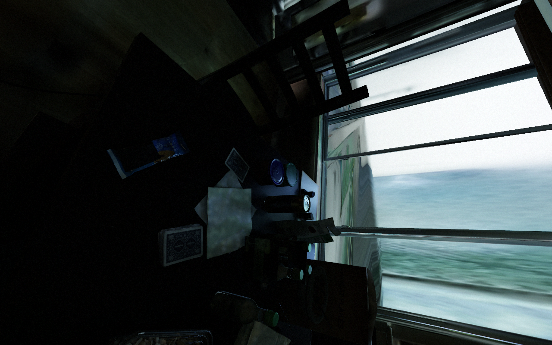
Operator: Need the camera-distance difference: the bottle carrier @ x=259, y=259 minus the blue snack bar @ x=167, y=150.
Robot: 14.7 cm
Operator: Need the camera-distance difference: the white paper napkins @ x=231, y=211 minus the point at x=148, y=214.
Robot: 17.1 cm
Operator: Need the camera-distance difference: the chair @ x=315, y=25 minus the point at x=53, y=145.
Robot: 30.6 cm
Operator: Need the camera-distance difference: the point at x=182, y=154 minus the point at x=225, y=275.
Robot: -8.2 cm
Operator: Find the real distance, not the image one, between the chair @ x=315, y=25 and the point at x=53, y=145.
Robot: 90.0 cm
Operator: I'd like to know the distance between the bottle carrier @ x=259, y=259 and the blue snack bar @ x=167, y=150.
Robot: 35.6 cm
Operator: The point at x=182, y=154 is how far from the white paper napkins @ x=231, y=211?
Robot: 19.8 cm
